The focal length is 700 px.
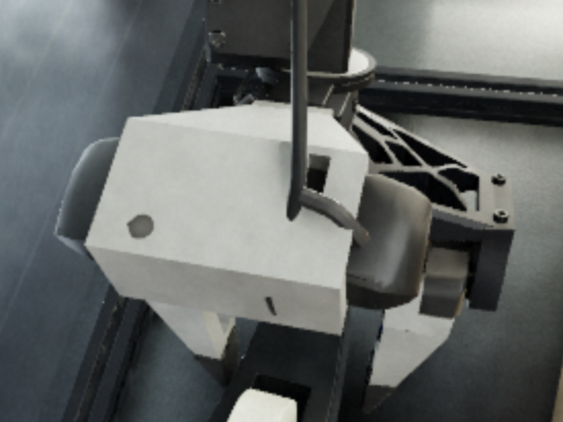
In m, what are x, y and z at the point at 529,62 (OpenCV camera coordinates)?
(0.161, -0.094, 0.454)

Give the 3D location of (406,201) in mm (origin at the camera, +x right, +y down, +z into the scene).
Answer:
(29, -2, 158)

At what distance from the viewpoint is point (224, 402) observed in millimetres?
295

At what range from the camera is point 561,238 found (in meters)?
0.374

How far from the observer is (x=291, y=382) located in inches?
11.85

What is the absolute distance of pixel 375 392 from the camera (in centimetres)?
29.1

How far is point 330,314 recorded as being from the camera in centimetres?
15.4

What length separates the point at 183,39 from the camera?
495 millimetres

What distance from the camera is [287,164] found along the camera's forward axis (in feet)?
0.510

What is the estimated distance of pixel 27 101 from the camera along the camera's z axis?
0.316 m

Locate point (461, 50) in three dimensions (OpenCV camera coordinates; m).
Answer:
(0.120, -0.104, 0.466)

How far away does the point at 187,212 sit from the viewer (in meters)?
0.153

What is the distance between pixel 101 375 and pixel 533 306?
22.0cm
